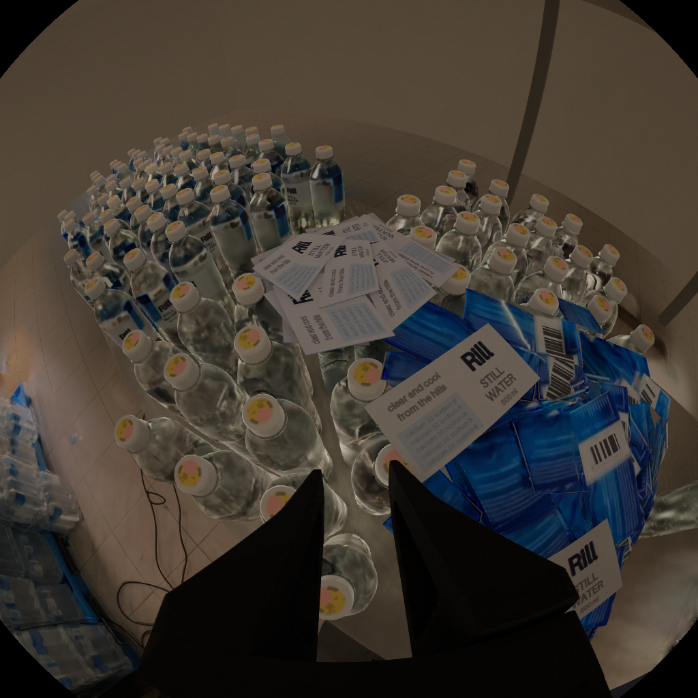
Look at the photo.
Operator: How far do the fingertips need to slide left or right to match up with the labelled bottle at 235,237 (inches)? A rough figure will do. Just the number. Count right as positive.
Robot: -7
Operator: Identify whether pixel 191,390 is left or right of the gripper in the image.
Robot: left
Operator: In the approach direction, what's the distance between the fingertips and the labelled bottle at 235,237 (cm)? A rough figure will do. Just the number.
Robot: 37
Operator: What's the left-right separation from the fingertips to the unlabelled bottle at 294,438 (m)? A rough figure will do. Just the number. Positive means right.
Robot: -0.04
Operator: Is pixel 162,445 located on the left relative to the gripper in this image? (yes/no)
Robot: Yes.
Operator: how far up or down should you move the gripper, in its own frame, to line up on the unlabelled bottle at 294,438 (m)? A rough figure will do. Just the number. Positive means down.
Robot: 0.06
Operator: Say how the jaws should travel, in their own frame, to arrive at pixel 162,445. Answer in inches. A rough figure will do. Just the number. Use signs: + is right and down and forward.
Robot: [-6, 3, 4]
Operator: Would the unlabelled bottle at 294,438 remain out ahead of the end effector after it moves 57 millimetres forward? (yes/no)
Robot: Yes.
